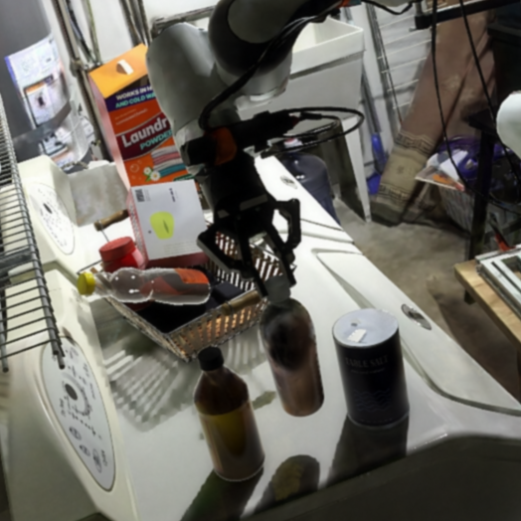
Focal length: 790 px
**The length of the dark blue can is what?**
15.9 cm

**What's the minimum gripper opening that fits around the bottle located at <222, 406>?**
6.8 cm

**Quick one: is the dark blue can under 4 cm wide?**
nope

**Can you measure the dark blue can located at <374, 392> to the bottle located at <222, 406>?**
20.3 cm

